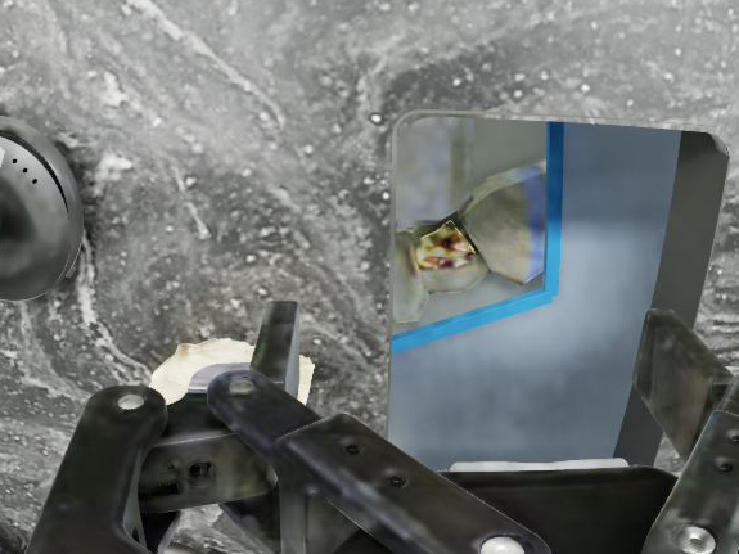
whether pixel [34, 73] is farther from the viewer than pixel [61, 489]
yes

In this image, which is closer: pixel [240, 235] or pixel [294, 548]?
pixel [294, 548]

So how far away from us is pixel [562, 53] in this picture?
24.2 centimeters

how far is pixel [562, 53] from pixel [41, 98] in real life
20.8 centimeters

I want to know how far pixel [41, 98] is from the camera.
24.8 centimeters

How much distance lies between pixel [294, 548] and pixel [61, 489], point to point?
3.7 centimeters

